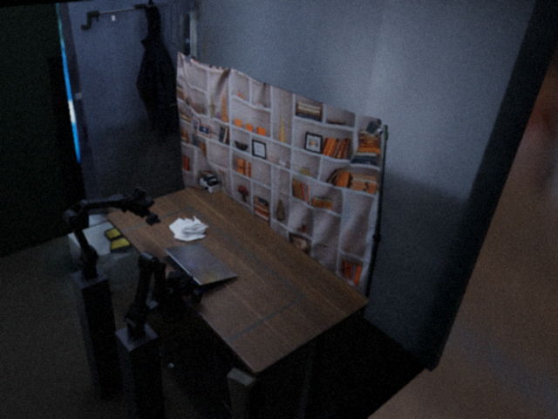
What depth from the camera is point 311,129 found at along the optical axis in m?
2.518

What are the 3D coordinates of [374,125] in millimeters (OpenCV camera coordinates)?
(426, -376, 2230)

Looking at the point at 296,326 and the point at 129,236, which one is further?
the point at 129,236

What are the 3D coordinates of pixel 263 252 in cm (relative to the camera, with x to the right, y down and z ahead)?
(-8.6, 24.4, 282.1)

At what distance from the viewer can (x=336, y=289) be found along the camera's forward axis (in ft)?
8.536

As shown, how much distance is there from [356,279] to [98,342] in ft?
4.707

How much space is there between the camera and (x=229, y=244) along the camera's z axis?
286.1 cm

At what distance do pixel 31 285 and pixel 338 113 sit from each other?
2.708 metres

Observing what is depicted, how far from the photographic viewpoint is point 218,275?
8.435 feet

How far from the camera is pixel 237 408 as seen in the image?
2220 mm

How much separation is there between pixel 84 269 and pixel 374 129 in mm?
1571

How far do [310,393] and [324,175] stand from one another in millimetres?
1143

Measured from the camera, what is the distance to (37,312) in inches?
137.57

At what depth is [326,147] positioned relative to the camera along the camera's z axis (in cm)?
248.9

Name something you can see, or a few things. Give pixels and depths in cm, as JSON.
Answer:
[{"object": "power strip", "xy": [208, 181], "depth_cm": 332.0}, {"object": "white cloth", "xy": [180, 230], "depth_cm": 290.4}, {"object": "laptop", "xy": [201, 263], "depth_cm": 263.8}]

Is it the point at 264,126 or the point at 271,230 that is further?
the point at 271,230

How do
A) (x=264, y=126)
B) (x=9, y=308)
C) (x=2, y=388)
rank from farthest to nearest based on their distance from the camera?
(x=9, y=308), (x=2, y=388), (x=264, y=126)

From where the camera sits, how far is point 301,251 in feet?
9.355
